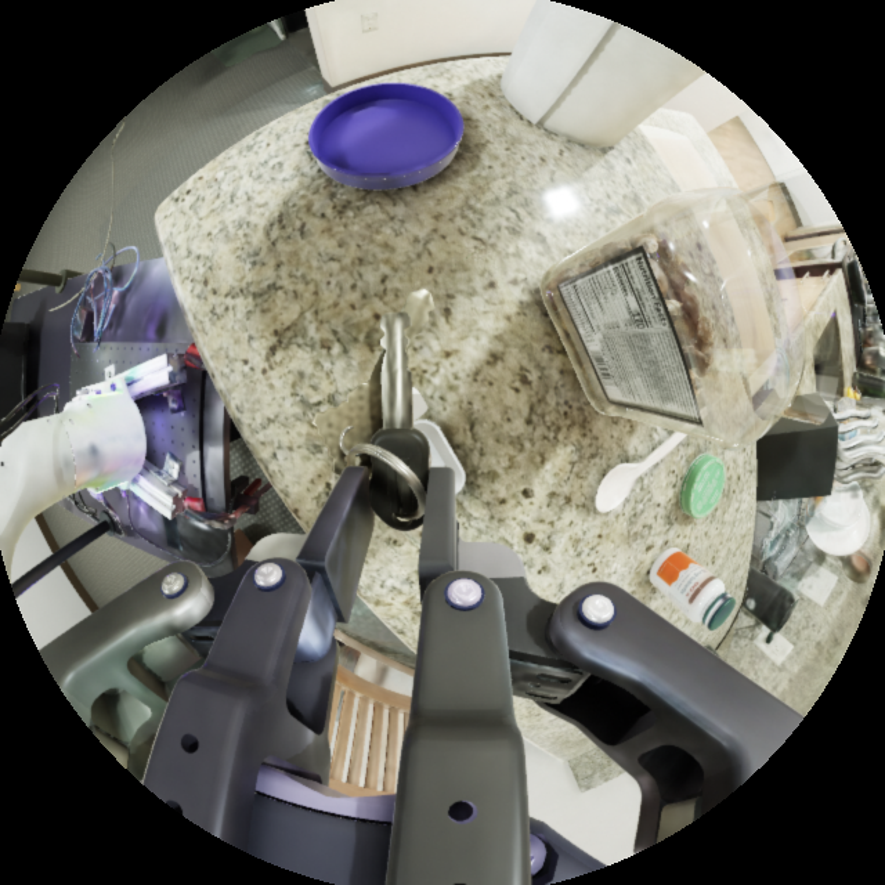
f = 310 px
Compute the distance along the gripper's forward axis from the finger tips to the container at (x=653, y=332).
I'd say 0.053 metres.
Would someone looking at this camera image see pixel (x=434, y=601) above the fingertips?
No.
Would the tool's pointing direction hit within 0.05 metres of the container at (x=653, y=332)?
no
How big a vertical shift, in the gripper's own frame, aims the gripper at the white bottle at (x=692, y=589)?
Just 0.170 metres down.
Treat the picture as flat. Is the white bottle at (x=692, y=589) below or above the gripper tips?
The white bottle at (x=692, y=589) appears below the gripper tips in the picture.
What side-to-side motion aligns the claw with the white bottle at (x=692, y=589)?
From here, 0.256 metres right.
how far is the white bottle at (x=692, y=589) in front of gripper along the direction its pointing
I'd say 0.062 metres.
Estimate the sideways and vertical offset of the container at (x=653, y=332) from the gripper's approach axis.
You'd move 0.109 metres right and 0.049 metres up.
